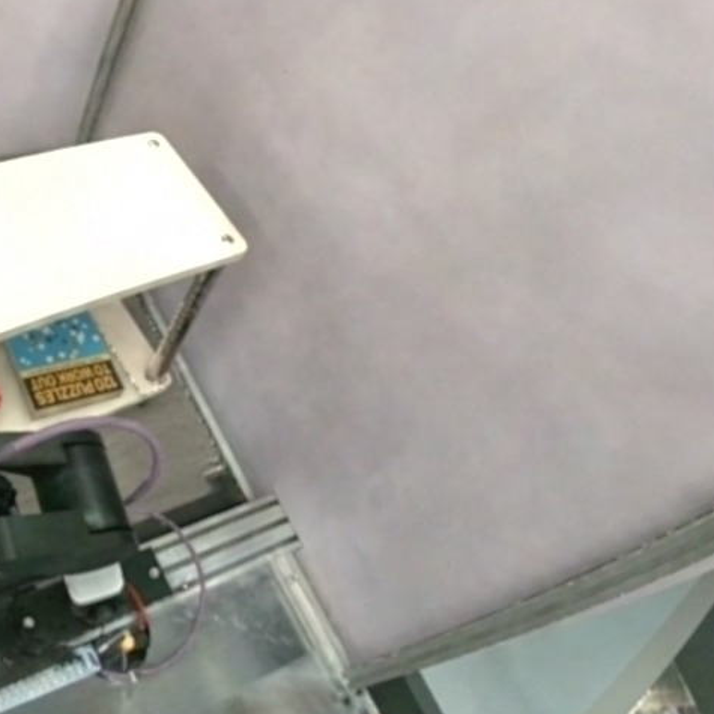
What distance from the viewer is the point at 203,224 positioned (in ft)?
2.44

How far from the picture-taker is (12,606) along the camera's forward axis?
2.354 feet

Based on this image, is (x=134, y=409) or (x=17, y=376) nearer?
(x=17, y=376)

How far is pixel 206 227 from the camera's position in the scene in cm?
74.2

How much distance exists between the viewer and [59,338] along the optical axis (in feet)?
2.85

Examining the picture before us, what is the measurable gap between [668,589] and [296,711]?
3.076 ft

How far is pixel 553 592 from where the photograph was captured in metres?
0.62

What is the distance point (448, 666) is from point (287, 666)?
0.28 meters

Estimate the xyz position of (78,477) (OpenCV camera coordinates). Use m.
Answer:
(-0.192, 0.083, 0.455)

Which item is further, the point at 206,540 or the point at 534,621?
the point at 206,540

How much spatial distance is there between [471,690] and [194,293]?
0.73 m

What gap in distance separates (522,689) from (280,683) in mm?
445

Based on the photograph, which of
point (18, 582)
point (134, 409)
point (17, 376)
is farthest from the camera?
point (134, 409)

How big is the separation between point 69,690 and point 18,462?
1.475ft

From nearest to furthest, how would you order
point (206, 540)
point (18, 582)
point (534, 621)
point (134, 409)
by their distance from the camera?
point (534, 621)
point (18, 582)
point (206, 540)
point (134, 409)

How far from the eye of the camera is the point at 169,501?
93.3 cm

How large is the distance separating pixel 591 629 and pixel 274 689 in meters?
0.66

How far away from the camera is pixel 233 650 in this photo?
849mm

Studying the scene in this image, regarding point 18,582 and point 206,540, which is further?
point 206,540

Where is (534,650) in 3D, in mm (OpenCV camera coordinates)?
(316, 493, 1113)

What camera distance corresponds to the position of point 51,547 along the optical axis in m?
0.41

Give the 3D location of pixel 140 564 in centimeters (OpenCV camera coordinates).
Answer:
(-27.0, 26.2, 83.1)

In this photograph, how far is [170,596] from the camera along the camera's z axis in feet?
2.79
